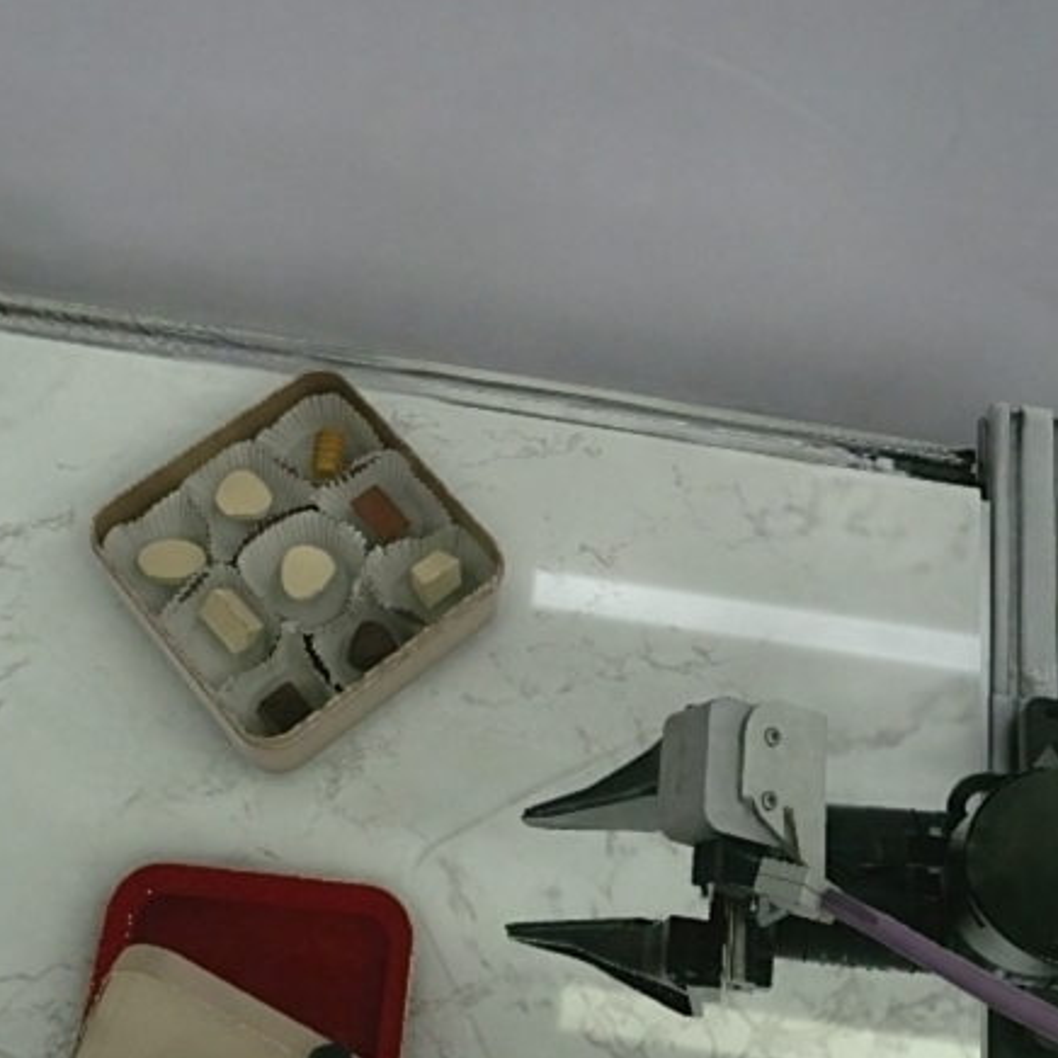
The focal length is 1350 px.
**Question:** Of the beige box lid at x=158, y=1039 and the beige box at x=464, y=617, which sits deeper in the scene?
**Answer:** beige box

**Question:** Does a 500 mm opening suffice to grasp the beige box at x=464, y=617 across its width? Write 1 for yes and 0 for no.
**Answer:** 1

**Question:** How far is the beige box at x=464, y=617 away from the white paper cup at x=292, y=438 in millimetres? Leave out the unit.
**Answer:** 182

